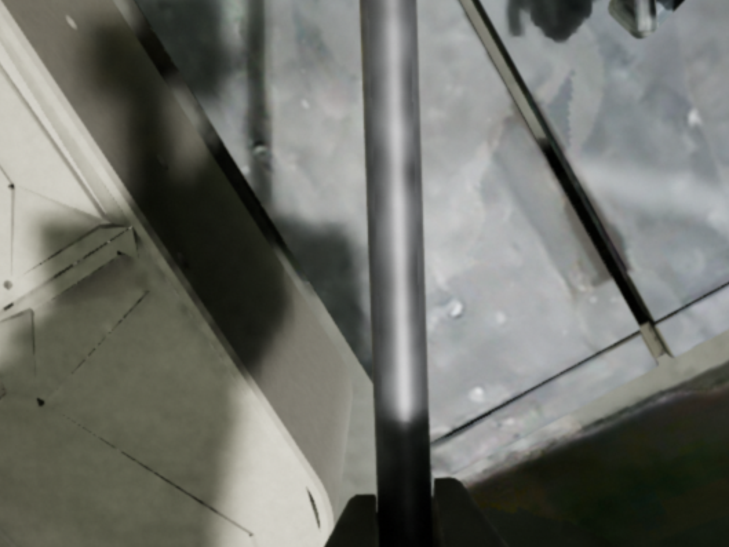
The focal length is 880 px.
What is the distance between the camera and pixel (462, 189)?

about 278 mm

Report the depth value at pixel (658, 185).

about 276 mm

So is pixel (412, 31) further from the camera than 160 mm, would you say?

no

Work out how far pixel (11, 240) is from the camera's viewpoint.

about 378 mm

